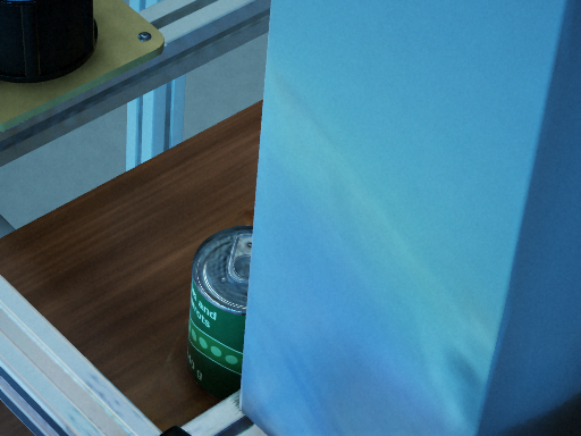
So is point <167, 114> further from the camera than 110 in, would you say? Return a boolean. false
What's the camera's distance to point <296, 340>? Estimated at 34.6 in.
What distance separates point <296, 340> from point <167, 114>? About 29.3 in.
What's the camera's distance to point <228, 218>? It's 44.2 in away.
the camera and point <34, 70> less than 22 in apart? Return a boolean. false
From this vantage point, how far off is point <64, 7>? Maybe 42.9 in.
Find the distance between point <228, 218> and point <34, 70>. That's roughly 6.0 in.
